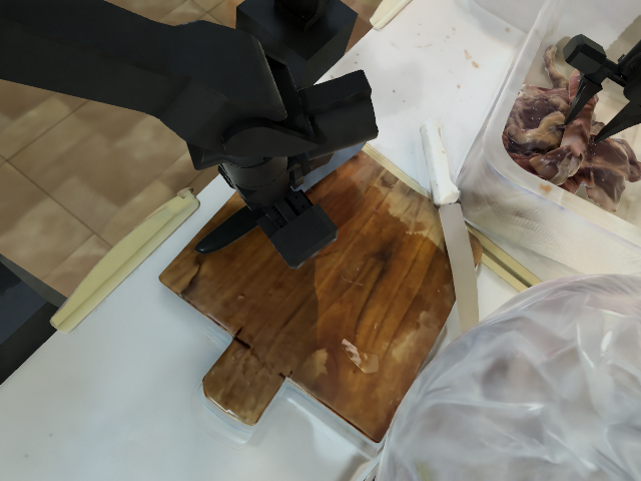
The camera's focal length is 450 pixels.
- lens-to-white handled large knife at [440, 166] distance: 61.2 centimeters
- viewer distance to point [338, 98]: 33.5 centimeters
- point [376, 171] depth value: 60.2 centimeters
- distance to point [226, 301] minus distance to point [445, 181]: -10.4 centimeters
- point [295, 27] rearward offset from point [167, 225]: 15.2 centimeters
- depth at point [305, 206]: 45.7 centimeters
